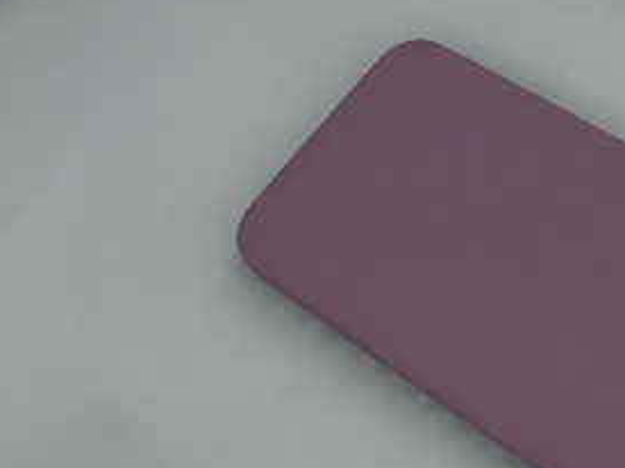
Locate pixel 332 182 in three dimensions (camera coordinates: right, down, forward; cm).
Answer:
(0.5, -1.2, 22.0)

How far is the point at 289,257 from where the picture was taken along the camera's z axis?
0.213m

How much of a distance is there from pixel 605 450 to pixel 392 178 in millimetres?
82

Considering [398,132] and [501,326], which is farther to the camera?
[398,132]

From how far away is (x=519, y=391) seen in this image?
7.26 inches

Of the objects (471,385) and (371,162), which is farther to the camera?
(371,162)

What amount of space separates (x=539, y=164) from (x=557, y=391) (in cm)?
5.6

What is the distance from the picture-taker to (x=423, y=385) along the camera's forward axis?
0.191 meters

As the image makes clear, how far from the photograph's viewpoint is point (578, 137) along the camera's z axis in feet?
0.688

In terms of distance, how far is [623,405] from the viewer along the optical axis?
17.8 centimetres

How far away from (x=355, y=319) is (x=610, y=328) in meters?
0.056

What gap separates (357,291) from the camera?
8.06 inches

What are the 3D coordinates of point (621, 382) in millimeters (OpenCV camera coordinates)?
(65, 31, 180)

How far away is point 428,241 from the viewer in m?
0.206

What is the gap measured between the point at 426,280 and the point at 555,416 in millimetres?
43

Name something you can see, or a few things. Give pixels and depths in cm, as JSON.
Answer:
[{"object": "phone", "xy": [446, 180], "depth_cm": 21.3}]

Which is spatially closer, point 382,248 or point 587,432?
point 587,432

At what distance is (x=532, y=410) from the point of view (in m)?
0.182
